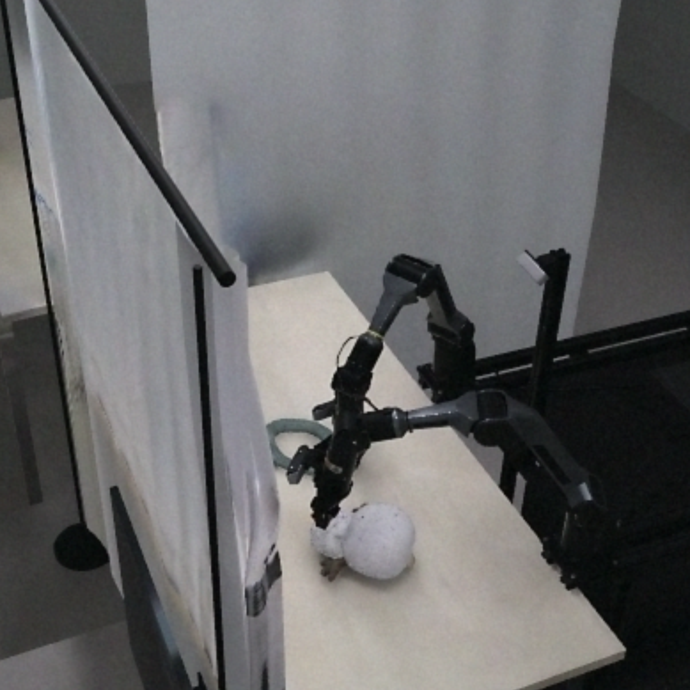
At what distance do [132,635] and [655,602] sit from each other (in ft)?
4.540

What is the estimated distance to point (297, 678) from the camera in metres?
2.004

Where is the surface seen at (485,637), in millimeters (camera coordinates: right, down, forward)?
(259, 542, 2090)

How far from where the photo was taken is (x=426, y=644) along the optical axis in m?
2.073

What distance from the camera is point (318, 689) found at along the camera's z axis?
78.21 inches

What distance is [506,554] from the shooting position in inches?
89.20

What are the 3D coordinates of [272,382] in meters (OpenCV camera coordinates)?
(-0.173, 0.089, 2.707)

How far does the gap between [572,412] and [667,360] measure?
1.134 feet

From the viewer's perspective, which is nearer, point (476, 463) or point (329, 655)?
point (329, 655)

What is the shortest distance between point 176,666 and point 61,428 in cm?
243.4

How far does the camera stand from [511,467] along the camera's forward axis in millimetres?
2857

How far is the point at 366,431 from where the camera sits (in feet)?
6.626

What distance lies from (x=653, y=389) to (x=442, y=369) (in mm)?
501

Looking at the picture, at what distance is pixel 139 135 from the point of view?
1.620 metres

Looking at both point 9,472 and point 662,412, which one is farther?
point 9,472

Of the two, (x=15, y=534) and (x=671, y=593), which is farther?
(x=15, y=534)

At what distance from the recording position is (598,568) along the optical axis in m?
2.188

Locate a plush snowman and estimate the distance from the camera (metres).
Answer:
[362,541], 2.144 metres
